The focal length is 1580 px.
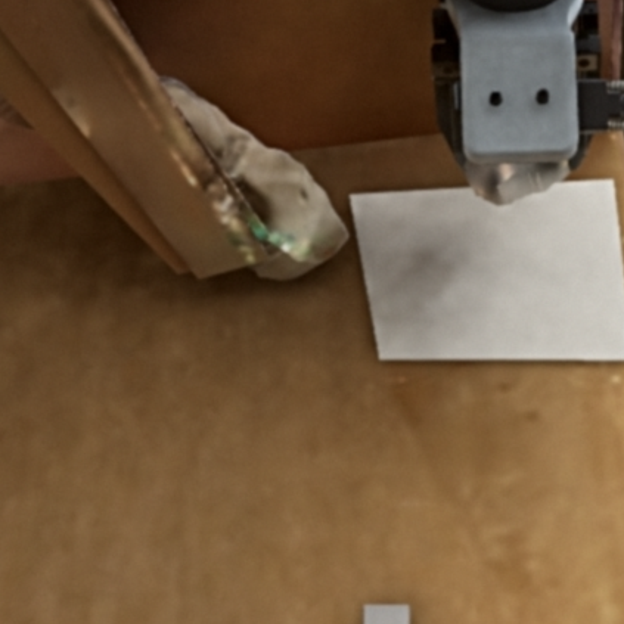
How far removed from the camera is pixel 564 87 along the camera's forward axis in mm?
671

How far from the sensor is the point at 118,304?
2.778 ft

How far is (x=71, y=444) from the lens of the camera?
79.0 cm

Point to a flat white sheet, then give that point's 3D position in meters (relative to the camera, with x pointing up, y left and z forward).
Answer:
[536,269], at (0.023, -0.117, 0.822)

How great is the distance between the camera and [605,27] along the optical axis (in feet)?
2.779

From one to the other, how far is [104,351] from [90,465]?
0.234ft

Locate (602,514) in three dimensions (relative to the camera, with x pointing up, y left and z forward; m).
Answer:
(-0.094, -0.135, 0.724)

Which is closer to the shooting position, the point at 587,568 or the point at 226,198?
the point at 587,568

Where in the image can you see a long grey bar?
[385, 620]

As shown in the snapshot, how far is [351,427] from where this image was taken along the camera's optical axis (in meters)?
0.775

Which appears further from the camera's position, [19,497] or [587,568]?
[19,497]

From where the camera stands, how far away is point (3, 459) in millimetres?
790

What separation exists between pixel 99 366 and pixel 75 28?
0.564ft

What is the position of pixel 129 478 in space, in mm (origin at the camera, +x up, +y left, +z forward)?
(-81, 88, 773)

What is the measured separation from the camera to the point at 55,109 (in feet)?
2.569

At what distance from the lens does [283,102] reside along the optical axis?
2.881 ft

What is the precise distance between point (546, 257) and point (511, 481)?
141 millimetres

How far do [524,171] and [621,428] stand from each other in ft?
0.444
